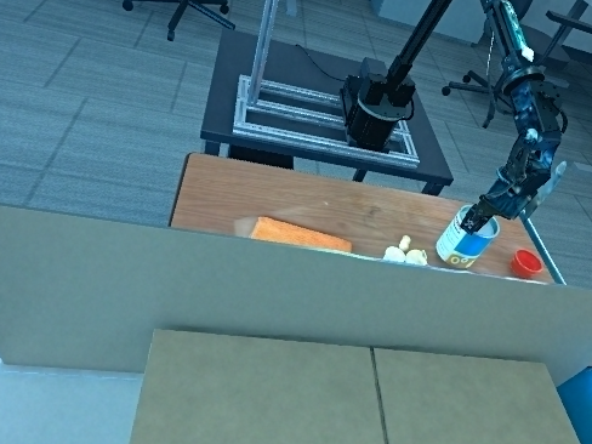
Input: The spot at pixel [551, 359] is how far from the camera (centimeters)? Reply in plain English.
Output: Maybe 58.6 cm.
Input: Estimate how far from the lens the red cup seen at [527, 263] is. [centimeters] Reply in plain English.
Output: The red cup seen at [527, 263] sits about 73.7 cm away.
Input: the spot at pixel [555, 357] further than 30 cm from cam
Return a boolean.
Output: True
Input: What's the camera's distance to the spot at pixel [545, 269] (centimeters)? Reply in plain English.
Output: About 75.0 cm.
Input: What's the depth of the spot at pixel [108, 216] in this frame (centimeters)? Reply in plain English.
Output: Depth: 150.1 cm.
